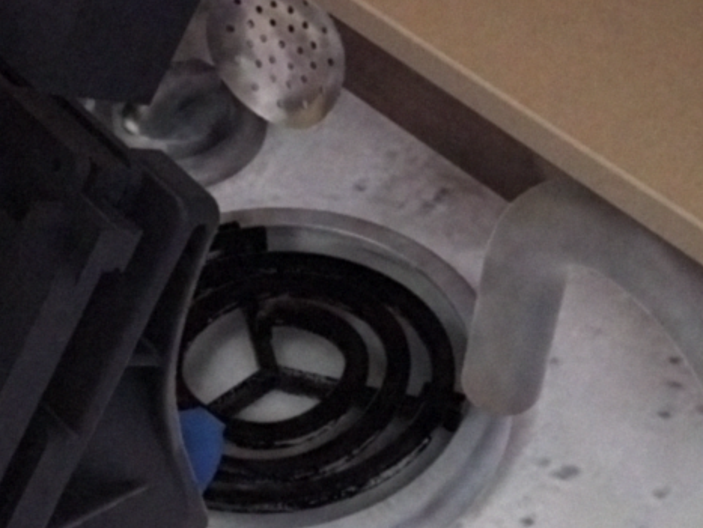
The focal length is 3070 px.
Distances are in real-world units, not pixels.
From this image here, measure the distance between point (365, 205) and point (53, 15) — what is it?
0.41 meters

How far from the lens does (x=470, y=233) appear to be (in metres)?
0.89

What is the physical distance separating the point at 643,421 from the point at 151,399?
0.879 feet

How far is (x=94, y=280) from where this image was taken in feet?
1.79

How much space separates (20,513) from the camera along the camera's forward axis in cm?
57.0

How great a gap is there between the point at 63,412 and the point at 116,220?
4.5 centimetres

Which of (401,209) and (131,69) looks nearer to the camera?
(131,69)

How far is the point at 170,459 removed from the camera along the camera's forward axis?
623mm

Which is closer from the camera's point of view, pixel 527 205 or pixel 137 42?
pixel 137 42

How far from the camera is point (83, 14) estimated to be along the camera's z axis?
494mm

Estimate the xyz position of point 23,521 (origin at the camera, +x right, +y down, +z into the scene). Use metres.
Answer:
(-0.061, 0.048, 0.572)

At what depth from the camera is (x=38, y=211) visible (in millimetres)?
543

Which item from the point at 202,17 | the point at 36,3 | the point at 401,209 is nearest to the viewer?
the point at 36,3

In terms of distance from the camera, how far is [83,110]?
0.57 m

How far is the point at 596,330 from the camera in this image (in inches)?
34.03

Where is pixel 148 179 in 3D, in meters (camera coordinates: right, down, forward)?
(-0.037, -0.015, 0.558)

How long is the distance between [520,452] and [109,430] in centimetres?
24.8

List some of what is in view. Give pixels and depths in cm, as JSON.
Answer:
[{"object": "silver perforated utensil", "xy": [241, 72], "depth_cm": 85.0}]
